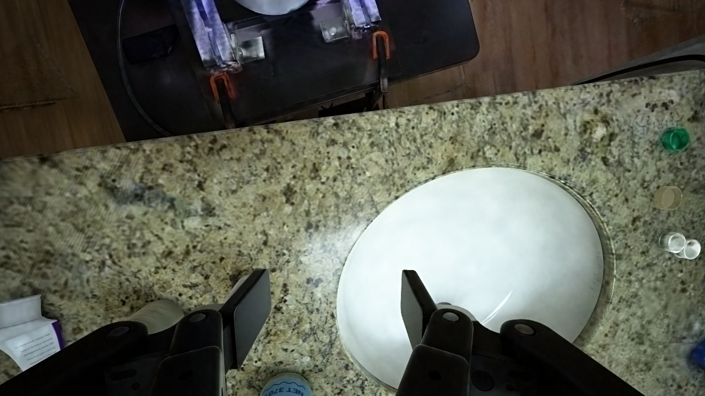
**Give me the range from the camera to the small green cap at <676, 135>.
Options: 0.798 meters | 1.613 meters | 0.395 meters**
0.395 meters

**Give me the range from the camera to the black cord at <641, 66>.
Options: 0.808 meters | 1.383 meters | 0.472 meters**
0.472 meters

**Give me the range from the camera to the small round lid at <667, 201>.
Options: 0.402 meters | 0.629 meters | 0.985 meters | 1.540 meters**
0.402 meters

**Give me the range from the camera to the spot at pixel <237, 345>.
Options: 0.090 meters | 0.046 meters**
0.090 meters

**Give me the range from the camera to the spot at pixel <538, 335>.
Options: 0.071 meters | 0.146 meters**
0.071 meters

